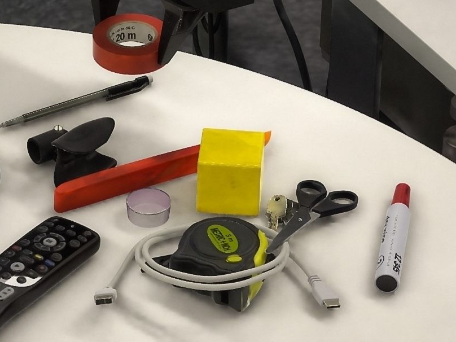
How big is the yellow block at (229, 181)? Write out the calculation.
True span ~ 6.8 cm
Opposite edges: (227, 214), (233, 129)
Apparent span = sqrt((233 - 227)**2 + (214 - 129)**2) = 85 px
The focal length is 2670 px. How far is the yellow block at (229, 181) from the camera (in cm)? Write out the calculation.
Distance = focal length * true span / apparent span = 2670 * 6.8 / 85 = 213.6 cm
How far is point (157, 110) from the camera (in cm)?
223.4
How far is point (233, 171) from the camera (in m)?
2.091
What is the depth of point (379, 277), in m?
2.033
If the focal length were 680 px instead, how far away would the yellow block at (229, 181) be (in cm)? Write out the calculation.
Distance = focal length * true span / apparent span = 680 * 6.8 / 85 = 54.4 cm
